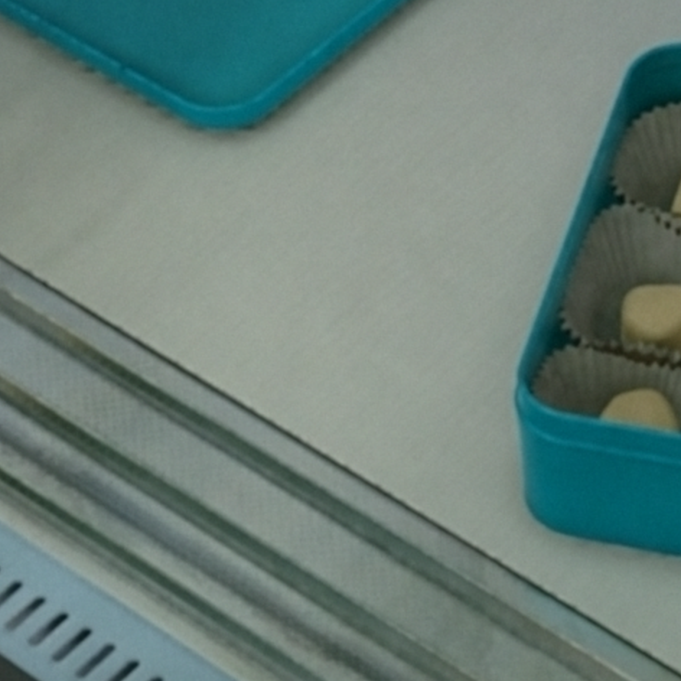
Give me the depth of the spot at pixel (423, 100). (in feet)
4.2 ft
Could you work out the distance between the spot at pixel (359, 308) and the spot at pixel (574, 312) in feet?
0.3 ft
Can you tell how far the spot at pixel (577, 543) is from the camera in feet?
3.7 ft
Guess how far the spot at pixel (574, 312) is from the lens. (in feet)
3.8 ft
